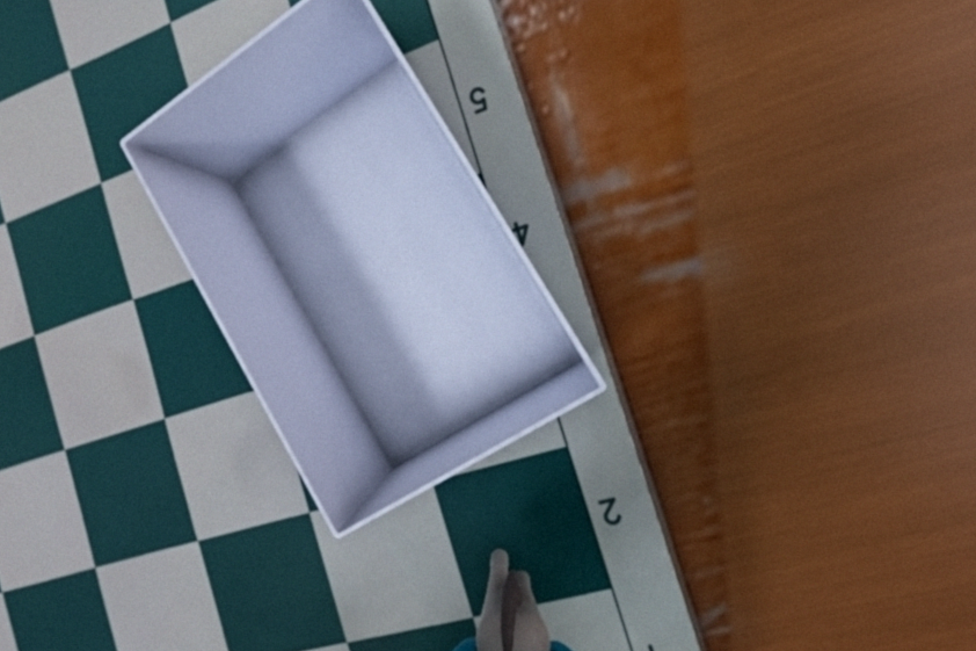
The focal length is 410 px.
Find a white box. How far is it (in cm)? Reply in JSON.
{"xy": [390, 405], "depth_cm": 17.1}
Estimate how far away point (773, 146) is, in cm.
15.4
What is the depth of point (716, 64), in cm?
15.6
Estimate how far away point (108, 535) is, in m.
0.194
